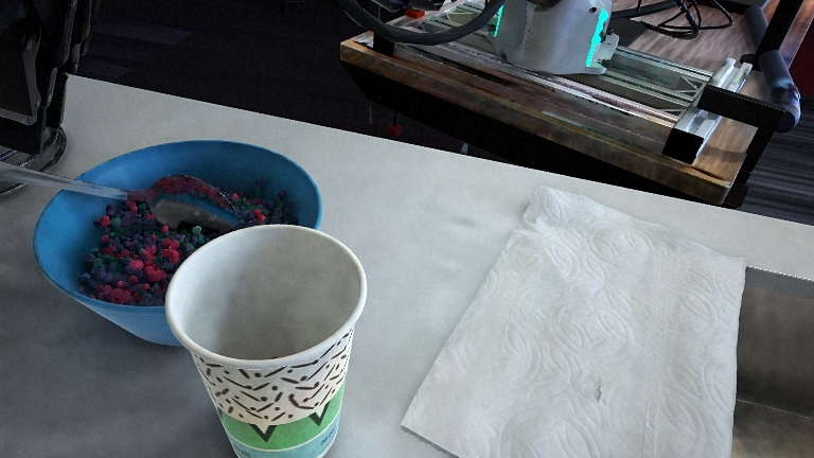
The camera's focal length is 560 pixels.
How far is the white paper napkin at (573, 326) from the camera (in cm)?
39.8
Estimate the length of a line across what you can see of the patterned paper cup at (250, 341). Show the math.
Physical size ≈ 7.2 cm
Edge pixels: (180, 341), (351, 341)
Size in pixels = 351 − 180 = 171 px
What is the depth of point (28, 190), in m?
0.477
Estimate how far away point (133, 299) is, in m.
0.355
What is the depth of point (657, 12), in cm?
113.7
